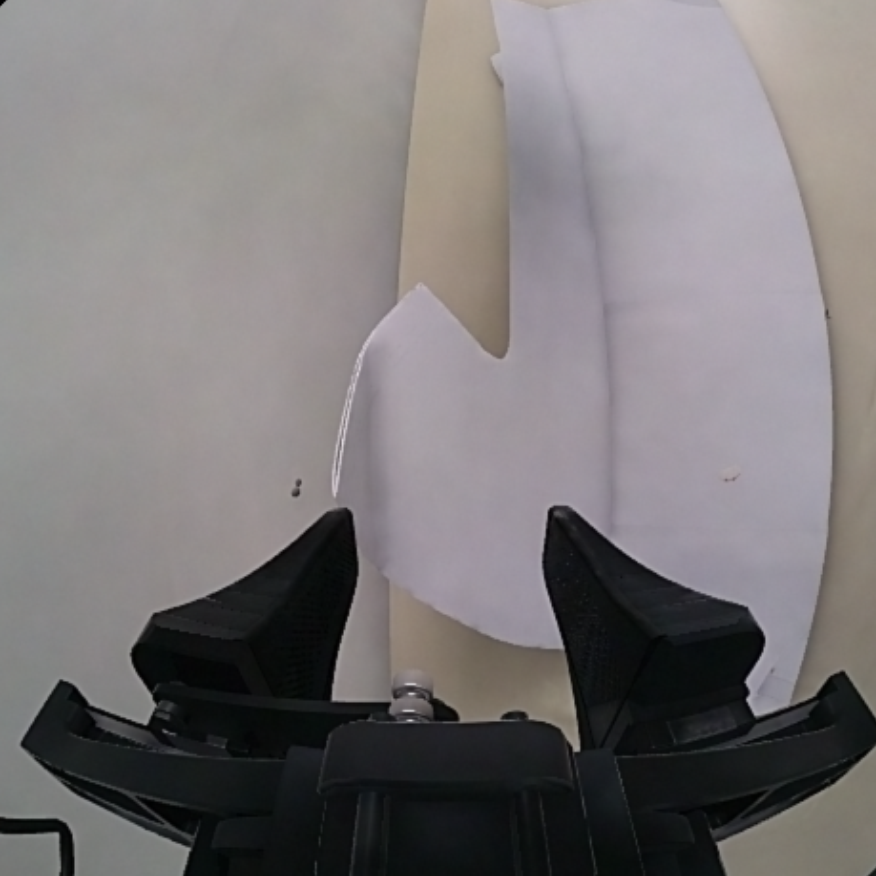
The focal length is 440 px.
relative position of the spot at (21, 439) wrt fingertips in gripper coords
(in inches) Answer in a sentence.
Shift 9 in to the left, 1 in up and 1 in forward.
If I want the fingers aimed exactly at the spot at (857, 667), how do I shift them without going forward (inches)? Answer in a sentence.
Move 13 in to the right and 7 in down.
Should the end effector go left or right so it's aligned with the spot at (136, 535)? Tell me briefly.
My answer: left.
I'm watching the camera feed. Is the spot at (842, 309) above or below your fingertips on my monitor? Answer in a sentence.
In the picture, the spot at (842, 309) is above the fingertips.
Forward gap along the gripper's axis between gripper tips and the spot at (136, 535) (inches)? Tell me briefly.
3 in along the approach axis.
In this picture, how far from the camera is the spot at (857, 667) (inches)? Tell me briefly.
Somewhere near 9 in.
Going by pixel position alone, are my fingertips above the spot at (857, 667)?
Yes.
